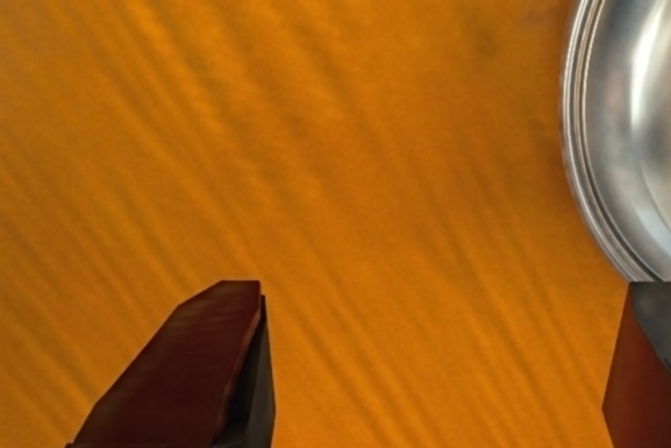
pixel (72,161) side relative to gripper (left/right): left
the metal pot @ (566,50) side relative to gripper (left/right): right
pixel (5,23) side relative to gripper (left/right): left
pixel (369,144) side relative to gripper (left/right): left
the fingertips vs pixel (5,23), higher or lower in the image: lower
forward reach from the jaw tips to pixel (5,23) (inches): 2
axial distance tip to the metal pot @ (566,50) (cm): 2
